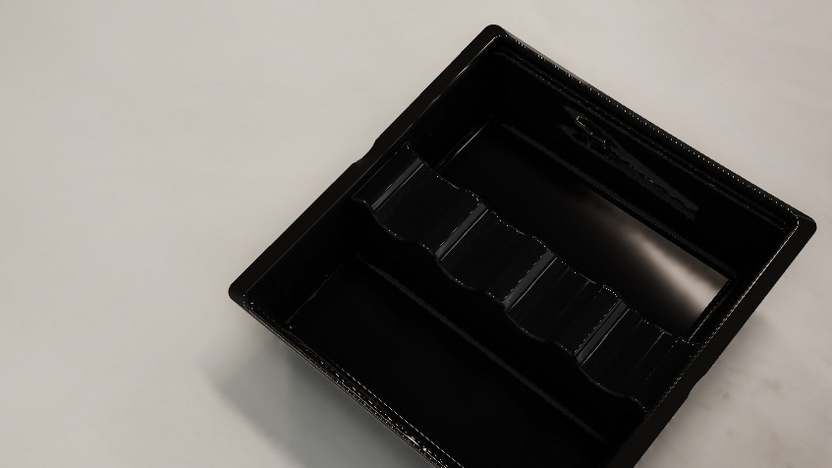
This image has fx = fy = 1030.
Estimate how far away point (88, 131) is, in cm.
45.3
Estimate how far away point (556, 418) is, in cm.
37.6
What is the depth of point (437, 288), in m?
0.389
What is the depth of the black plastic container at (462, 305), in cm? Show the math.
True span ≈ 14.3 cm
Edges: (371, 148), (688, 395)
Span in pixels = √((688 - 371)² + (395 - 148)²) = 402 px
Depth = focal length × true span / span in pixels = 1030 × 14.3 / 402 = 36.6 cm
